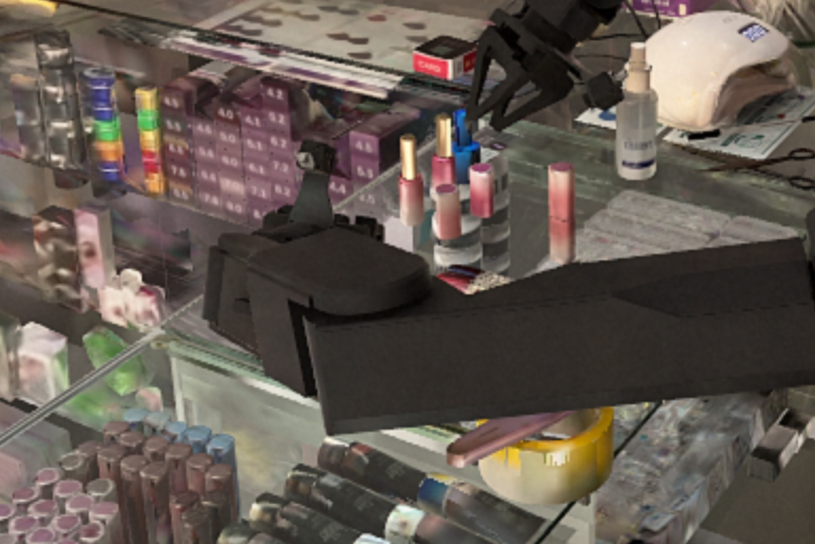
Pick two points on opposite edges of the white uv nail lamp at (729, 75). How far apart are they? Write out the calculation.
Physical span ≈ 12.5 cm
Edges: (714, 10), (738, 113)
Span in pixels = √((738 - 714)² + (113 - 10)²) = 106 px
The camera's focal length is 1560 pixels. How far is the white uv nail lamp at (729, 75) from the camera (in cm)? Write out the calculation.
Distance = focal length × physical span / span in pixels = 1560 × 12.5 / 106 = 184.0 cm
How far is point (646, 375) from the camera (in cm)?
99.7
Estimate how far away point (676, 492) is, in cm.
153.9
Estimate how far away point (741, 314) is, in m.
0.981
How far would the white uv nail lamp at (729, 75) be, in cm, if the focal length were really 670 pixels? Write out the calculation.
Distance = focal length × physical span / span in pixels = 670 × 12.5 / 106 = 79.0 cm
